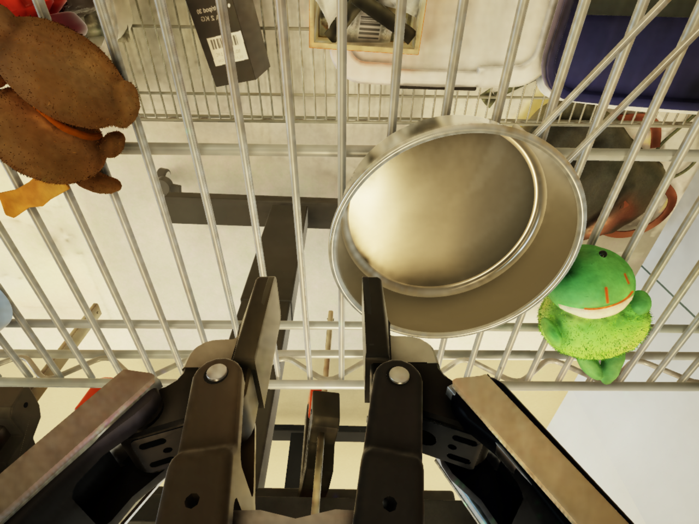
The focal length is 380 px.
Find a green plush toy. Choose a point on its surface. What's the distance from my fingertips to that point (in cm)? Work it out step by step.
Where the fingertips would meet: pixel (320, 297), depth ≈ 13.6 cm
Green plush toy: pixel (606, 326), depth ≈ 17.2 cm
Forward = object depth − fingertip depth = 17.2 − 13.6 = 3.6 cm
Right of the fingertips ≈ 12.7 cm
Down from the fingertips ≈ 1.6 cm
Straight-line distance = √(forward² + right² + down²) = √(3.6² + 12.7² + 1.6²) = 13.3 cm
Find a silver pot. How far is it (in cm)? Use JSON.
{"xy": [473, 196], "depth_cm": 16.4}
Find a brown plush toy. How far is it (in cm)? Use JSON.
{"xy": [45, 113], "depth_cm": 12.2}
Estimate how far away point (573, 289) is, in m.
0.166
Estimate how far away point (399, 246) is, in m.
0.180
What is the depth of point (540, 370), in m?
1.350
